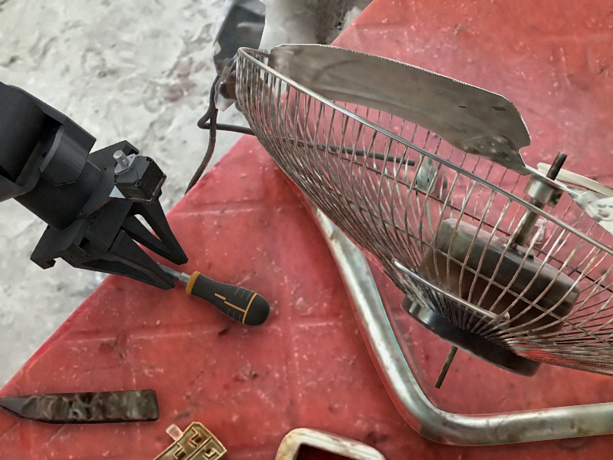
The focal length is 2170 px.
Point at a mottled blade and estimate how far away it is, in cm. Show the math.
Location: (34, 406)
Endpoints: (6, 411), (157, 404)
Size in the image = √((157 − 6)² + (411 − 404)²) = 151 px
True size ≈ 11.4 cm
Distance = focal length × true size / size in the image = 2170 × 11.4 / 151 = 163.8 cm
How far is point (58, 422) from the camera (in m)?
1.628
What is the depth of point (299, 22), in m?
2.527
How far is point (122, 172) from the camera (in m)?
1.560
